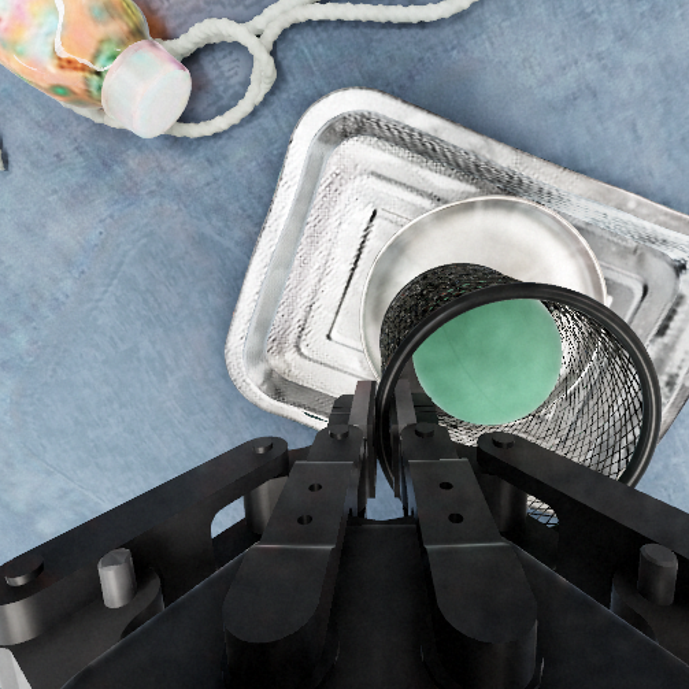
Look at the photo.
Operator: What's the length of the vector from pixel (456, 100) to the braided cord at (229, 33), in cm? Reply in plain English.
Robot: The distance is about 11.9 cm.
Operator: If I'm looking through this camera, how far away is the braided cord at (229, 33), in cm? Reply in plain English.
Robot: 20.9 cm or so.
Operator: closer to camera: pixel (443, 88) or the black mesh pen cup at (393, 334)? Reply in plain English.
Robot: Closer: the black mesh pen cup at (393, 334)
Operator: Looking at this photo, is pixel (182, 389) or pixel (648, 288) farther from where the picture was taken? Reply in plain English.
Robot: Pixel (182, 389) is further.
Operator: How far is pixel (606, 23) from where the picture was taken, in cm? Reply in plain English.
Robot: 21.2 cm.
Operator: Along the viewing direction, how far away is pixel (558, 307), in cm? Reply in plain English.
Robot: Maybe 17.3 cm.
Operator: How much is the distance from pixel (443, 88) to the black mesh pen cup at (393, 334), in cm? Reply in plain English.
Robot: Roughly 14.8 cm.
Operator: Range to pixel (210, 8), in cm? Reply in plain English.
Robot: It's roughly 22.7 cm from the lens.
